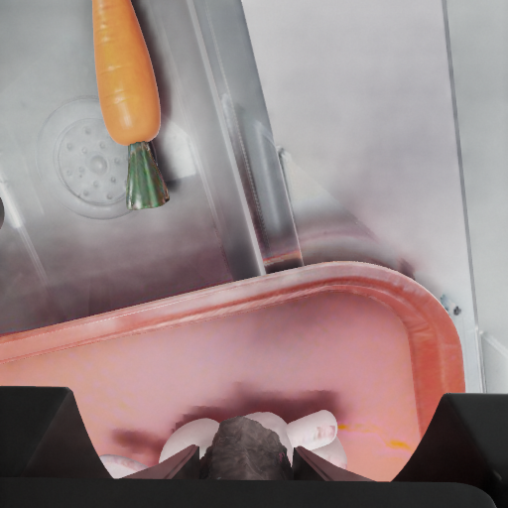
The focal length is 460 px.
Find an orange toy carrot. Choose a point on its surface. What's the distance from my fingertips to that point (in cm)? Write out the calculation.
Where the fingertips would meet: pixel (242, 456), depth ≈ 15.1 cm
Orange toy carrot: pixel (133, 88), depth ≈ 20.8 cm
Forward = object depth - fingertip depth = 20.8 - 15.1 = 5.7 cm
Right of the fingertips ≈ -5.1 cm
Down from the fingertips ≈ -14.1 cm
Straight-line distance = √(forward² + right² + down²) = √(5.7² + (-5.1)² + (-14.1)²) = 16.0 cm
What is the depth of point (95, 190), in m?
0.249
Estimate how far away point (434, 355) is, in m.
0.204
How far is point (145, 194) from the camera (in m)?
0.224
